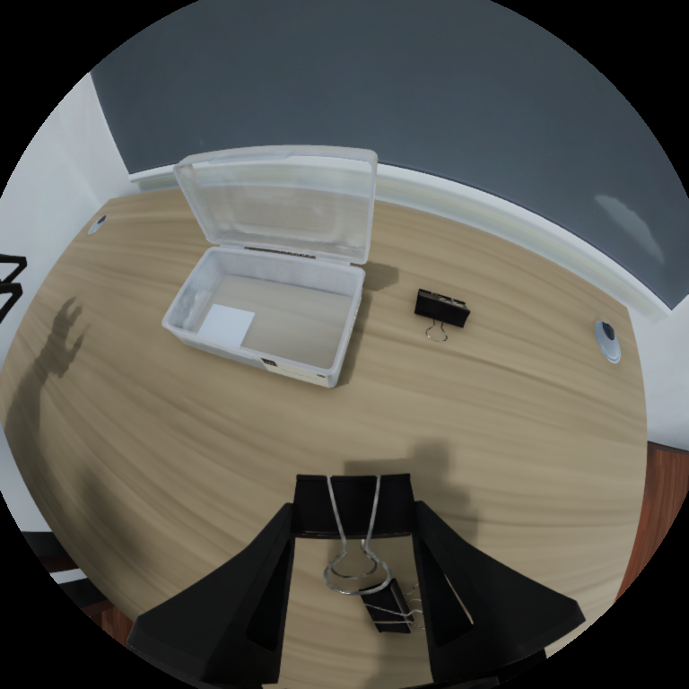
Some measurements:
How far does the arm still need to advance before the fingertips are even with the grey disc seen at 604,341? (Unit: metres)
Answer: 0.146 metres.
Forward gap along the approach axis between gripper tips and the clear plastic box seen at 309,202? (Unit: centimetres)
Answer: 13.2 centimetres.
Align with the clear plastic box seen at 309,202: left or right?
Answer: Left.
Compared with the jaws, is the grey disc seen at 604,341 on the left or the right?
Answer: Right.
